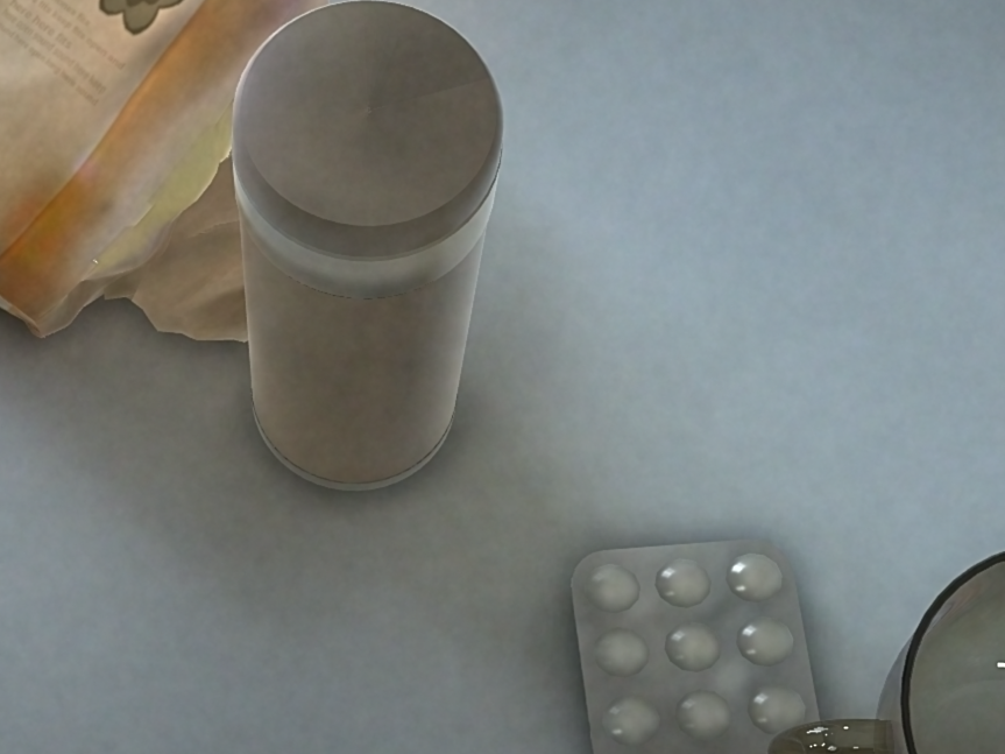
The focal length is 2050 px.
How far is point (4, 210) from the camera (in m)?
0.70
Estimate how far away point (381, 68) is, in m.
0.53
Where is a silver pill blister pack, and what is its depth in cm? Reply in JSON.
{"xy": [685, 719], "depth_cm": 64.4}
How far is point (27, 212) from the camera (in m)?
0.70
